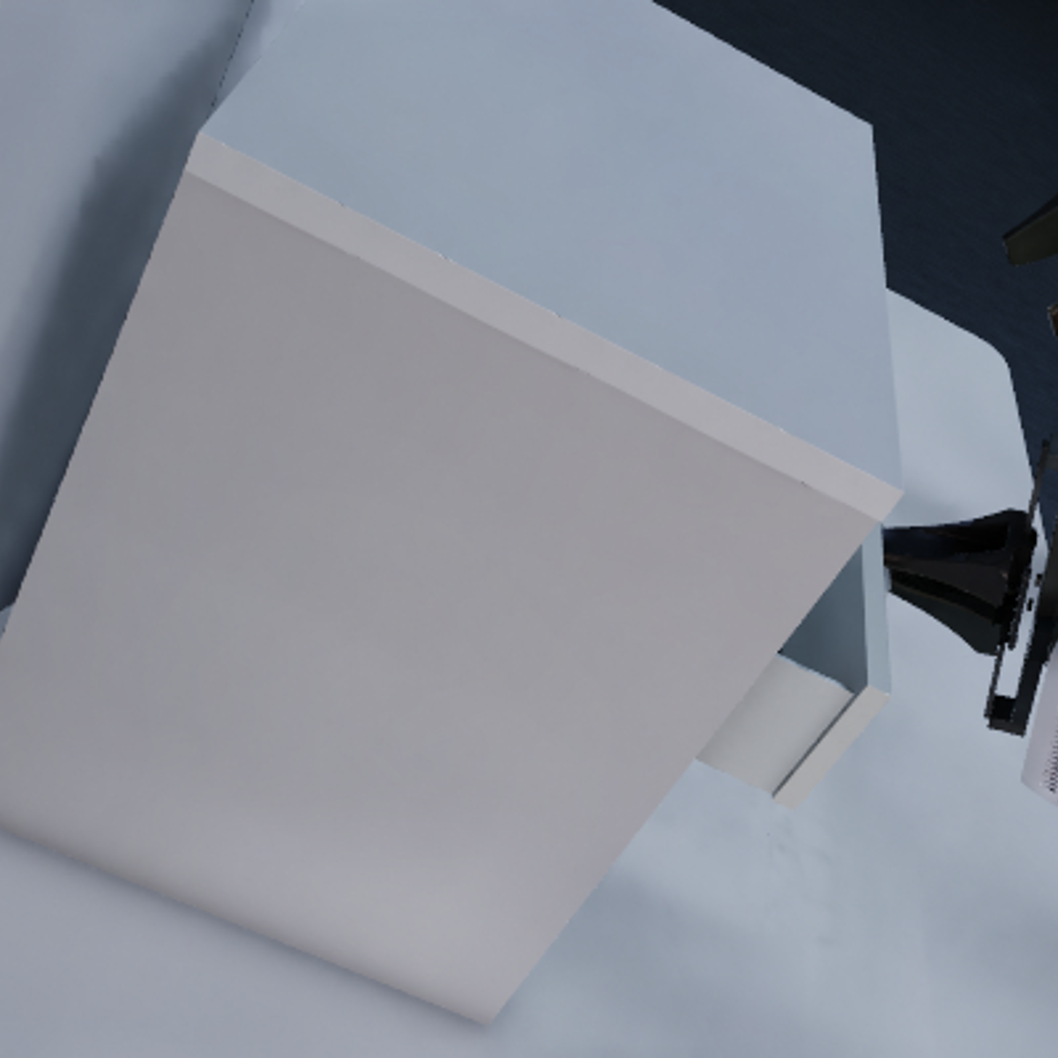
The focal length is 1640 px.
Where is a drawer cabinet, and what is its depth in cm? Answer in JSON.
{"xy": [638, 448], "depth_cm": 56.9}
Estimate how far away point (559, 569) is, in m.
0.601
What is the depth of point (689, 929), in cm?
86.2
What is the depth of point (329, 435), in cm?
57.6
